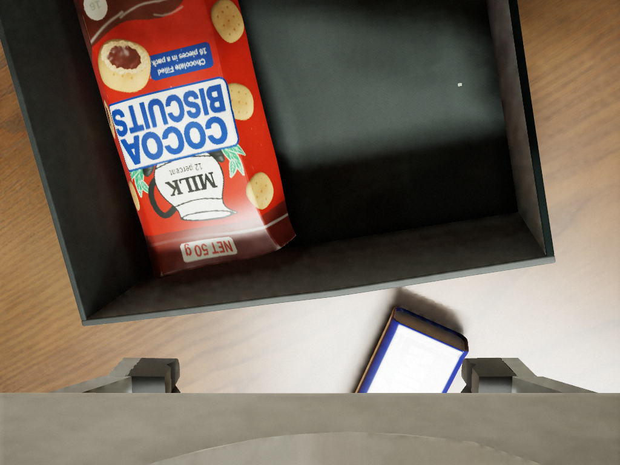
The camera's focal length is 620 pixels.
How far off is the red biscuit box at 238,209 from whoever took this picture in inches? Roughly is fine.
11 inches.
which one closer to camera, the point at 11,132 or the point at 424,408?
The nearer one is the point at 424,408.
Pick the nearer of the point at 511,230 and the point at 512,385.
It looks like the point at 512,385 is nearer.
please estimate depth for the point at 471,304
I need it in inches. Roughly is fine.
12 inches or so.
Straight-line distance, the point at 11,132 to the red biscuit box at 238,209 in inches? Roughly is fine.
About 6 inches, straight-line.
